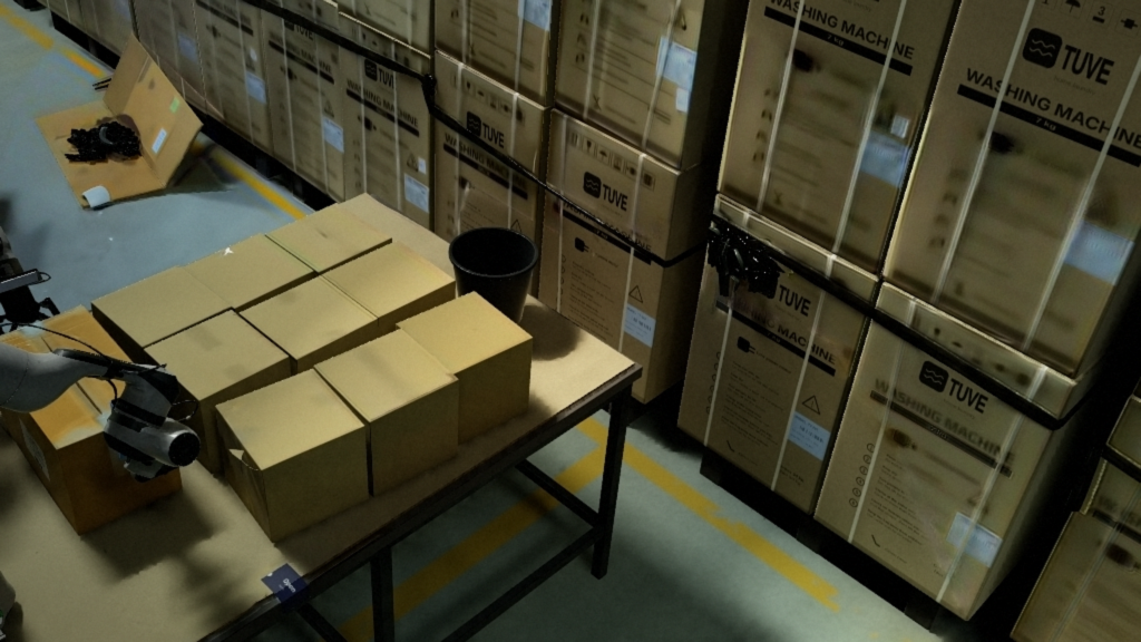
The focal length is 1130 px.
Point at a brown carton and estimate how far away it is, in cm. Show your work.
Location: (291, 447)
Endpoints: (265, 386), (326, 519)
Size in the image = √((326 − 265)² + (519 − 386)²) = 146 px
Actual size ≈ 35.2 cm
Depth = focal length × actual size ÷ size in the image = 1130 × 35.2 ÷ 146 = 272.4 cm
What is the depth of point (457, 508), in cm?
401.2
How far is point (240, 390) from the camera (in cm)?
275.2
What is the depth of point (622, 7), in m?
3.50
